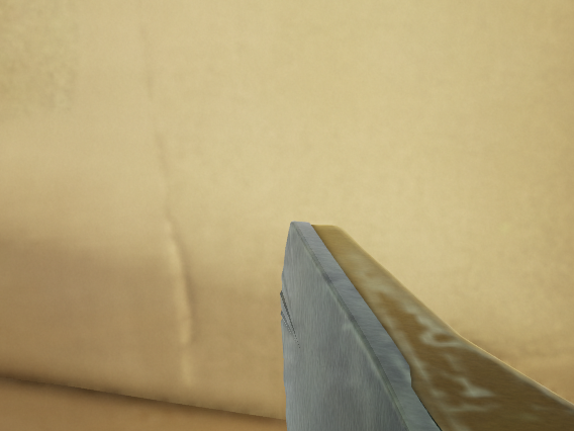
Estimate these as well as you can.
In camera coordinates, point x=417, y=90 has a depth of 0.258 meters.
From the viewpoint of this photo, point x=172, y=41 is 0.263 meters away.
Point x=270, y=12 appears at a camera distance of 0.258 meters.
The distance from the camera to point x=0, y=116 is 0.275 meters.
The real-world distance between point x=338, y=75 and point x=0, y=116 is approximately 0.063 meters.
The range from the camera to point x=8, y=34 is 0.268 meters.
